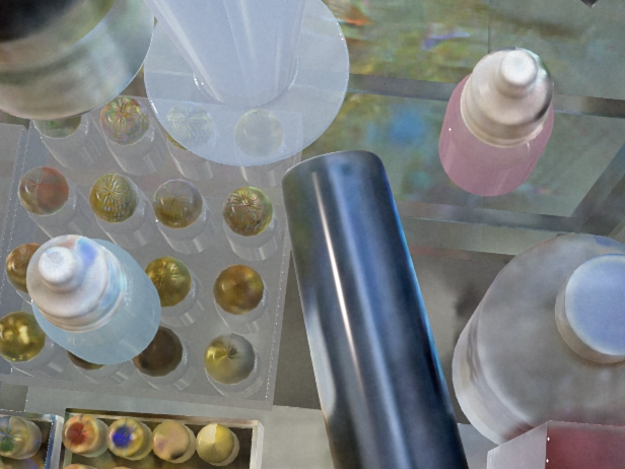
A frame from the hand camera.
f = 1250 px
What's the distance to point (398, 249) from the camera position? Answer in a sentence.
Point (398, 249) sits 12.4 inches from the camera.

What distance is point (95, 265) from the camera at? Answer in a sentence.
Judging by eye, point (95, 265) is 10.9 inches from the camera.

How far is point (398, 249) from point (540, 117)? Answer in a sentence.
The distance from point (398, 249) to point (540, 117) is 2.1 inches.

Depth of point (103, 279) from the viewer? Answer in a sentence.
Point (103, 279) lies at roughly 10.9 inches from the camera.

